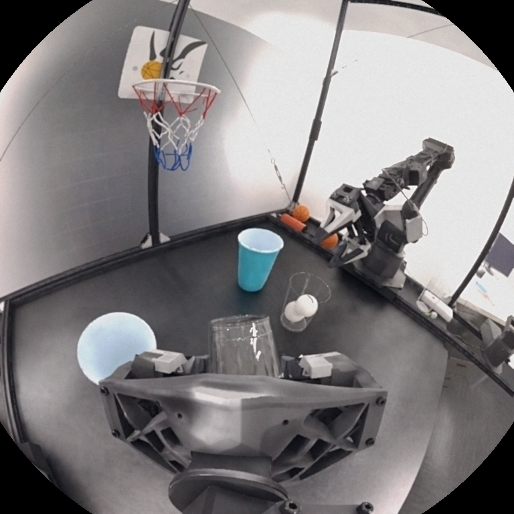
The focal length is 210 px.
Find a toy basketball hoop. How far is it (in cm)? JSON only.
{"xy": [181, 77], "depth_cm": 29.1}
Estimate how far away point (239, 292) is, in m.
0.441
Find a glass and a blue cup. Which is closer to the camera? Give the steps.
Glass: pixel (292, 312), depth ~ 35.1 cm
Blue cup: pixel (254, 262), depth ~ 38.8 cm
Compare the depths: 35.1 < 38.8
Closer: glass
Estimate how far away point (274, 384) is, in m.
0.074
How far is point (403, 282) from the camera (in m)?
0.511
